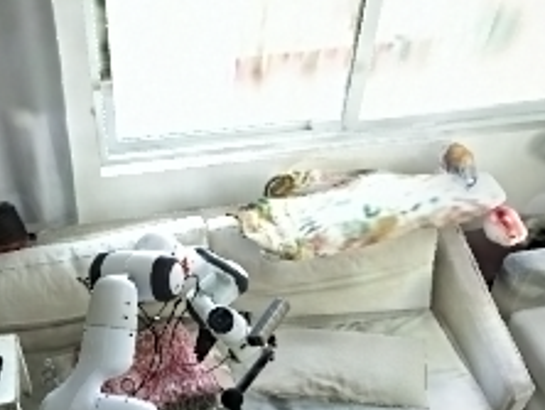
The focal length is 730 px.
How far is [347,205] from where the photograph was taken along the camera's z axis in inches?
100.99

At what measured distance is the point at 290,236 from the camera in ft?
8.107

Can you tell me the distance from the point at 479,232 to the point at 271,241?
38.73 inches

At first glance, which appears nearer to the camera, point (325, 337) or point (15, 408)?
point (15, 408)

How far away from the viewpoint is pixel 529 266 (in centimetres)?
270.9

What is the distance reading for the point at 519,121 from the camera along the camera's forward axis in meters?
2.901

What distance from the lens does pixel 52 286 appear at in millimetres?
2310

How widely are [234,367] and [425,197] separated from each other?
87.8 centimetres

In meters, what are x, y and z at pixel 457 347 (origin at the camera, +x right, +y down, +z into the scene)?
(0.651, 0.509, 2.669)

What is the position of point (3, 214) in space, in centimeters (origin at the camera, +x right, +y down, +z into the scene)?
(-87.7, 2.6, 232.4)

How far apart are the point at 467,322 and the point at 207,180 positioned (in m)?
1.023

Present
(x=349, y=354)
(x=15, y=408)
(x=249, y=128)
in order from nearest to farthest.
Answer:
(x=15, y=408)
(x=349, y=354)
(x=249, y=128)

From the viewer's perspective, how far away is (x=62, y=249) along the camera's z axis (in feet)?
7.741

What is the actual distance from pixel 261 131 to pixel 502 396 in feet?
3.921

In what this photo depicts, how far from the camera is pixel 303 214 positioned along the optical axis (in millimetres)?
2519

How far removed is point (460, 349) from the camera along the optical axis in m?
2.653
